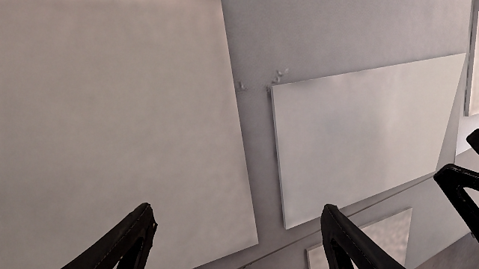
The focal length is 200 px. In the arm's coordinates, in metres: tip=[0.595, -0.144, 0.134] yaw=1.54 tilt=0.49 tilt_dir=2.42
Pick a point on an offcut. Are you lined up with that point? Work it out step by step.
Offcut: at (356, 114)
Going straight down, the gripper lands at: (211, 165)
Offset right in the image ≈ 0.145 m
Offset up in the image ≈ 0.037 m
Image right, in the arm's axes = (cos(yaw), sin(yaw)) = (cos(1.54), sin(1.54)) = (0.031, 1.000)
Image up, in the arm's axes = (-sin(yaw), cos(yaw)) = (-1.000, 0.031)
Move = offset right × image right + offset up × image up = 0.145 × (0.031, 1.000) + 0.037 × (-1.000, 0.031) = (-0.033, 0.146) m
New position = tip + move = (0.595, -0.144) + (-0.033, 0.146) = (0.562, 0.002) m
Distance to move = √((-0.033)² + 0.146²) = 0.150 m
Lined up (within 0.02 m)? 0.150 ≥ 0.02, so no
